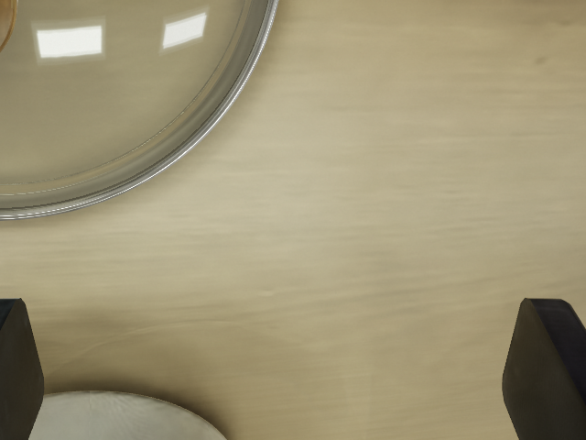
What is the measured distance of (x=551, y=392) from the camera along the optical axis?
0.311 ft

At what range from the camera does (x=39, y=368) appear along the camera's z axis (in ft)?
0.36

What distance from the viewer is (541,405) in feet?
0.32

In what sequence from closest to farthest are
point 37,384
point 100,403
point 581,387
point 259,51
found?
point 581,387
point 37,384
point 259,51
point 100,403

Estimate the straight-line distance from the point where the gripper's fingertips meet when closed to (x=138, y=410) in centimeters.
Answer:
17.6

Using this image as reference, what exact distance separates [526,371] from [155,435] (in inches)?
7.68

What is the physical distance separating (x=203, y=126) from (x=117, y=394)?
5.10 inches

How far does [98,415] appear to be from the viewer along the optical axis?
0.26m

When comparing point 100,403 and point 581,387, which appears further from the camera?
point 100,403

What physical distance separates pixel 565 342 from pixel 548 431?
0.044ft

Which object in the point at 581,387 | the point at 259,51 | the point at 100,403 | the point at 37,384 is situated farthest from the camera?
the point at 100,403

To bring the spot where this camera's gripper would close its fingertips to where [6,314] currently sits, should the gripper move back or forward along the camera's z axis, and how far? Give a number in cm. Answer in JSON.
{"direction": "back", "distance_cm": 2.1}

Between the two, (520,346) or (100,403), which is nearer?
(520,346)

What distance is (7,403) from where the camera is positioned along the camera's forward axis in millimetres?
96

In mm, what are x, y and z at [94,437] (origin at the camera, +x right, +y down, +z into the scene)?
(-76, 84, 251)

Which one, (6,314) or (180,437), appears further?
(180,437)

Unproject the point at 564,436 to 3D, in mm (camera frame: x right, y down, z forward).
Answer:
(37, 29, 91)

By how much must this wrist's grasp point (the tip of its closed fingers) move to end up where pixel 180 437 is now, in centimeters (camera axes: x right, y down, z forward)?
(-4.3, 7.5, 15.4)

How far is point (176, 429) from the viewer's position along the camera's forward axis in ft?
0.90

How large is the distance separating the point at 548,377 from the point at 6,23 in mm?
122

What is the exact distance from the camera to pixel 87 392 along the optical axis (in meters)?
0.27

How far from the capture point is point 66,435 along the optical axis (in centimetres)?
24.9

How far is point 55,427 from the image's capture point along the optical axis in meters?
0.25

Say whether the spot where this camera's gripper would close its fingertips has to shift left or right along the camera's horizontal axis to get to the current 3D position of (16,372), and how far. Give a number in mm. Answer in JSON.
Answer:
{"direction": "left", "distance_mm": 39}

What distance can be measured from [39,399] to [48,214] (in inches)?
4.43

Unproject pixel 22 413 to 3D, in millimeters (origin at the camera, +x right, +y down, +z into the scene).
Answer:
(-43, 30, 102)
